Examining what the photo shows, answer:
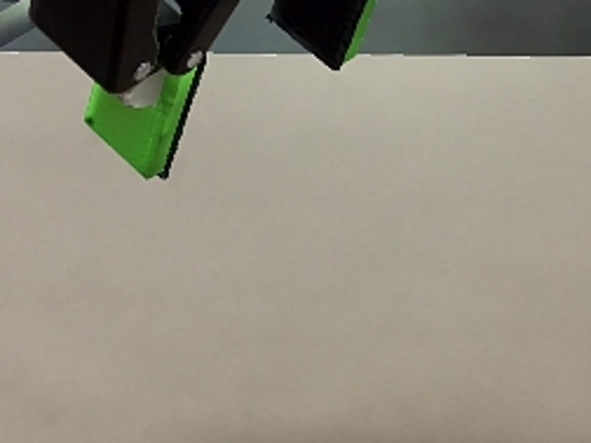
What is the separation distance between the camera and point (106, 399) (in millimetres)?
562

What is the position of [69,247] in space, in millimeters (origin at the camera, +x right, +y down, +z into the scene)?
(-79, 9, 645)

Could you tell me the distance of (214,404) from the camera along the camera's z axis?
0.563 m

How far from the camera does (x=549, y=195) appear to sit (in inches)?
27.55

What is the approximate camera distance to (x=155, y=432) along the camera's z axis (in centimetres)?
54.8

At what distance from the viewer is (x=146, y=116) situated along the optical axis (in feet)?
1.400

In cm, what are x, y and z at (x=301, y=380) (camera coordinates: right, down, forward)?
(0.2, 4.9, 57.8)

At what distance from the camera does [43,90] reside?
0.762 meters

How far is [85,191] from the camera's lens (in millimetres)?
683

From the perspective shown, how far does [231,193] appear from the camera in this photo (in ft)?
2.256

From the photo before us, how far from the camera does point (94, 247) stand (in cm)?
64.6
